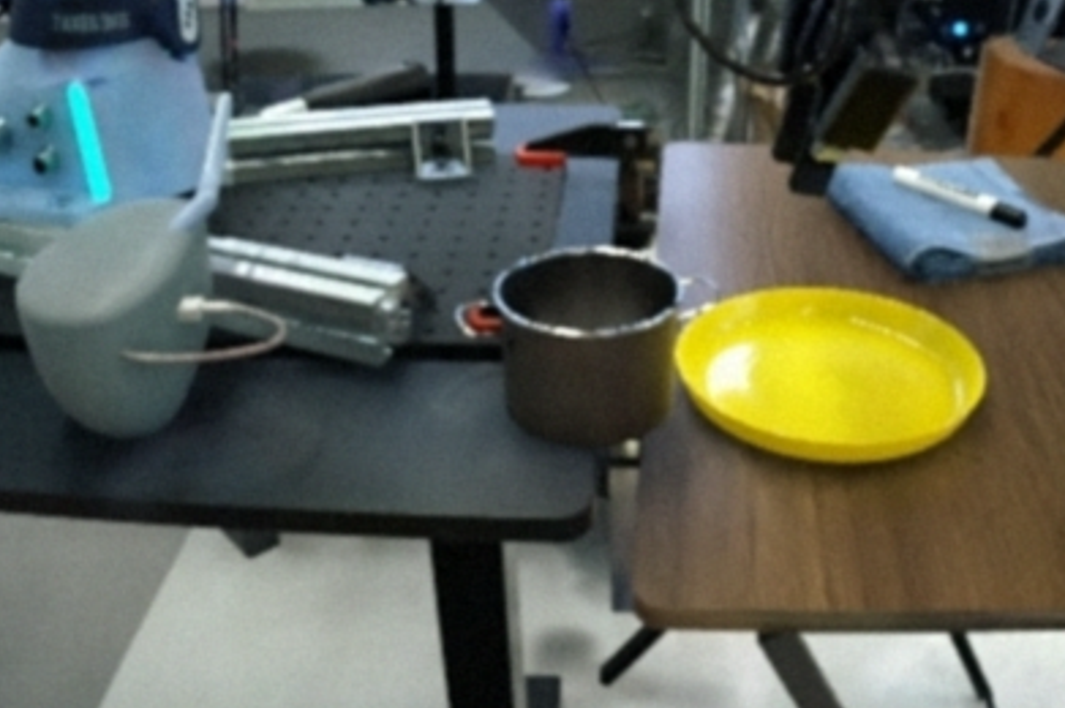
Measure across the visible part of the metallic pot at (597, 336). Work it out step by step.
Physical size ≈ 11.1 cm
Edges: (473, 302), (674, 379)
Size in pixels = √((674 − 473)² + (379 − 302)²) = 215 px
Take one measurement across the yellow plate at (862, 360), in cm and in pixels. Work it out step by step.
Physical size ≈ 18.2 cm
Edges: (680, 375), (983, 375)
Size in pixels = 983 − 680 = 303 px
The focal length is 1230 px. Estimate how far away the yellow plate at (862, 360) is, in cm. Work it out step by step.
Depth = focal length × physical size / size in pixels = 1230 × 18.2 / 303 = 73.9 cm
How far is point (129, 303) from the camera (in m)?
0.535
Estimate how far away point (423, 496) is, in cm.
57.1
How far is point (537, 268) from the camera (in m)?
0.650
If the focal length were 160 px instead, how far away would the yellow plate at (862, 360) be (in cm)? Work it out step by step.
Depth = focal length × physical size / size in pixels = 160 × 18.2 / 303 = 9.6 cm
